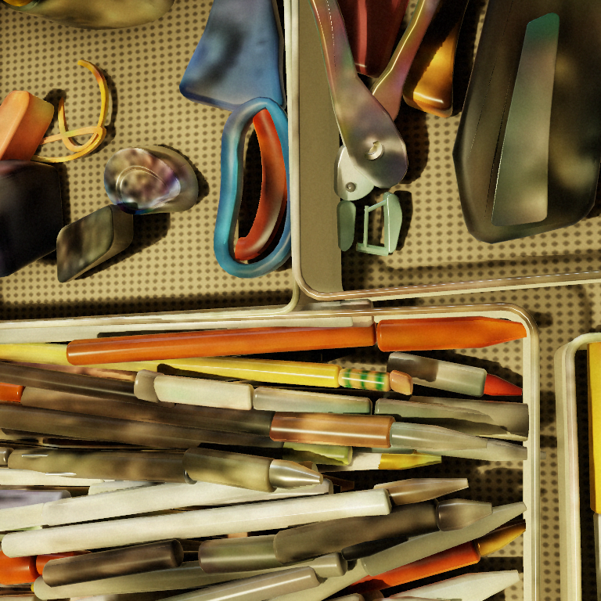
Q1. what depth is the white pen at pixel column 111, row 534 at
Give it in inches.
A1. About 11.7 in

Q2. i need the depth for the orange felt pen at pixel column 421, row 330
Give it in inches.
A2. About 10.8 in

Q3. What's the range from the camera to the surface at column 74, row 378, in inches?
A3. About 11.9 in

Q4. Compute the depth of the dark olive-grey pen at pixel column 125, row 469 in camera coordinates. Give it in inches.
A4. About 11.6 in

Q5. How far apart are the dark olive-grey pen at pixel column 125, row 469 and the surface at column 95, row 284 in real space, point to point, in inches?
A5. About 3.3 in

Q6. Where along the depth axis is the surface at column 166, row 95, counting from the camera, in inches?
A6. About 13.3 in

